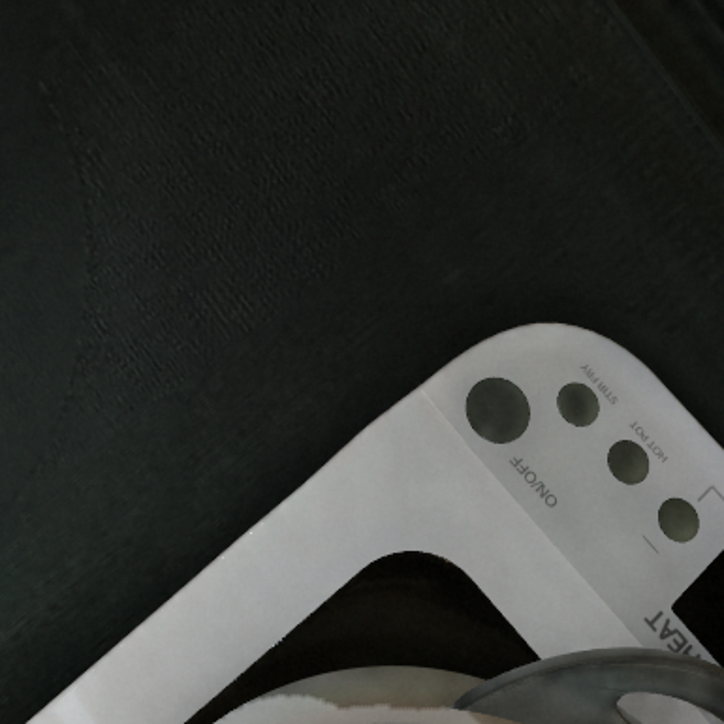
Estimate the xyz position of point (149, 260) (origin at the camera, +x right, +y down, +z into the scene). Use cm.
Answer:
(-4.8, -2.3, 21.7)

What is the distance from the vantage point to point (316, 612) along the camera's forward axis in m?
0.178

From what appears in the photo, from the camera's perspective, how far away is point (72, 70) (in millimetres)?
220

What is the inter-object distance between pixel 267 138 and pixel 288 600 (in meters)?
0.104

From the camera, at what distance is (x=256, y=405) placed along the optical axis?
21.5cm

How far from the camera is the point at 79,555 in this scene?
213 millimetres

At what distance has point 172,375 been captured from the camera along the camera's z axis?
215 millimetres

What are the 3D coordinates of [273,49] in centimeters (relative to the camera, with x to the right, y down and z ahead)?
(-2.0, -7.1, 22.0)

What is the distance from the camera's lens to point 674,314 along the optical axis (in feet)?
0.704

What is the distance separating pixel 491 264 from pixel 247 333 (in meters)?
0.057

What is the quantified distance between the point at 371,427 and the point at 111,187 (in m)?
0.087

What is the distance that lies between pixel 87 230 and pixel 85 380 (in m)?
0.034

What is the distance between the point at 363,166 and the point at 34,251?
3.04 inches

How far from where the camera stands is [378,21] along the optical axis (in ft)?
0.721

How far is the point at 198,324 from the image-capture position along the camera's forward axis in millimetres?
216

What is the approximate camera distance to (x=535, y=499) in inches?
7.09

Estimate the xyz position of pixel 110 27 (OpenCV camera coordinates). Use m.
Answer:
(-0.058, -0.076, 0.221)

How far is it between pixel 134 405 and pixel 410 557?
7.6 centimetres
